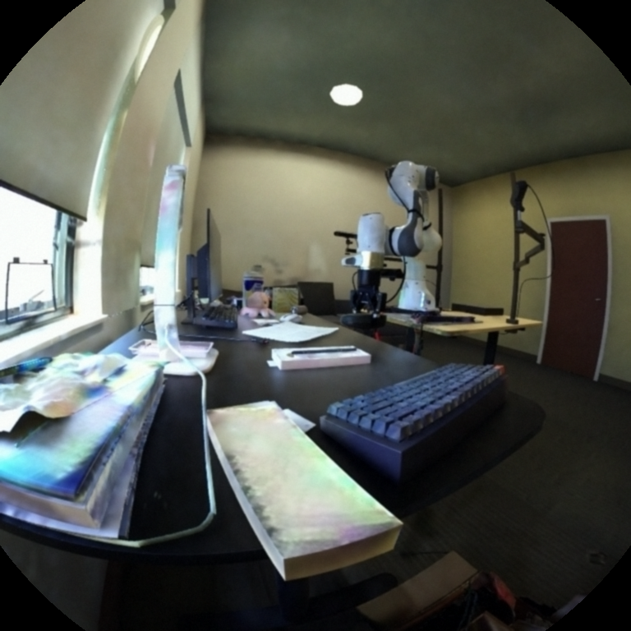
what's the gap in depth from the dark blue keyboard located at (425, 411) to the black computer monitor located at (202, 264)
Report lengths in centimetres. I'd say 56.5 cm.
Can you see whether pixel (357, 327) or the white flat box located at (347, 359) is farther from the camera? Pixel (357, 327), by depth.
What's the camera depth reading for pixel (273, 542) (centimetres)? The camera is 11.4 cm from pixel (273, 542).
